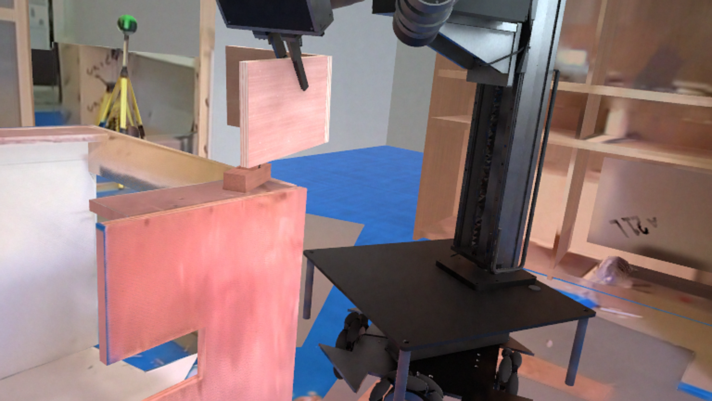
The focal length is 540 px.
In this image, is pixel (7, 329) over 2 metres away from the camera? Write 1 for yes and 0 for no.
0
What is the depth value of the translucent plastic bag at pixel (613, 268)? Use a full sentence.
The distance from the camera to the translucent plastic bag at pixel (613, 268) is 2.22 metres.
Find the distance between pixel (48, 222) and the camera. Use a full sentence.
Judging by eye, pixel (48, 222) is 1.30 metres from the camera.
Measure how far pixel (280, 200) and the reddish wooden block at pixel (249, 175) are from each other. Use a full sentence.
Pixel (280, 200) and the reddish wooden block at pixel (249, 175) are 0.06 metres apart.
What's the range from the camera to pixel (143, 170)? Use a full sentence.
Looking through the camera, pixel (143, 170) is about 1.20 metres away.
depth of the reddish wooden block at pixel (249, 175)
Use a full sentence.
Looking through the camera, the reddish wooden block at pixel (249, 175) is about 0.86 metres away.
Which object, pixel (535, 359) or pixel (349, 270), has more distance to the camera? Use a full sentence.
Out of pixel (535, 359) and pixel (349, 270), the one further from the camera is pixel (535, 359).
